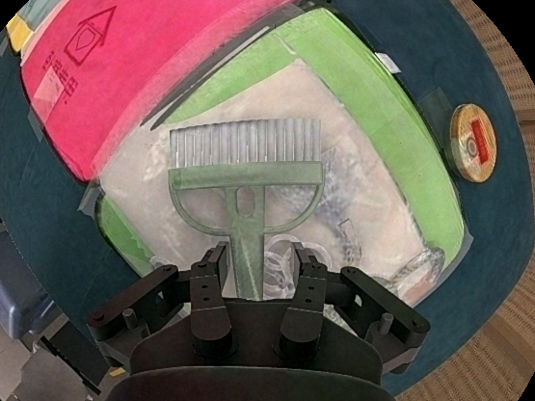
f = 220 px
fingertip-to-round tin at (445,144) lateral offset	right 6.8 in
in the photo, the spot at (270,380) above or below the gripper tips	below
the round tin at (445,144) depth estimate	5.3 in
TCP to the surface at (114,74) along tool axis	0.8 in
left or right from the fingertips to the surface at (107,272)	left
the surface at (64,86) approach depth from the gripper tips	0.8 in
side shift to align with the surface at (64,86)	left 8.0 in
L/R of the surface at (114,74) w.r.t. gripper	left
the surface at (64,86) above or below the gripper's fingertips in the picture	above
